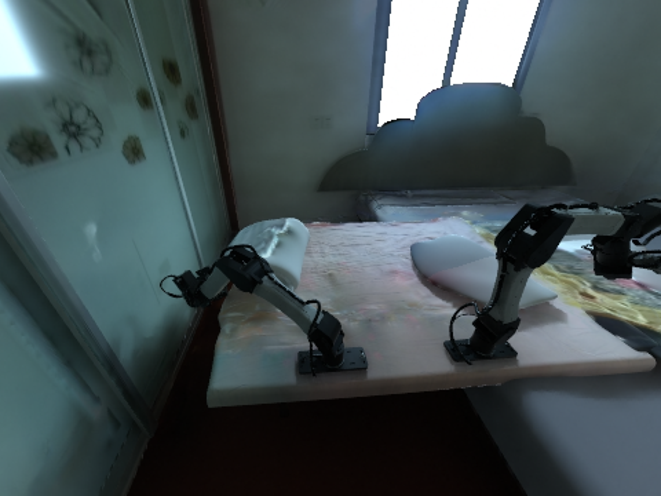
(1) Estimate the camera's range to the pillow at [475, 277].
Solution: The pillow at [475, 277] sits about 107.0 cm away.
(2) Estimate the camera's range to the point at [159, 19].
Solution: The point at [159, 19] sits about 117.6 cm away.
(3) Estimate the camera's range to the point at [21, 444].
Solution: The point at [21, 444] sits about 51.5 cm away.
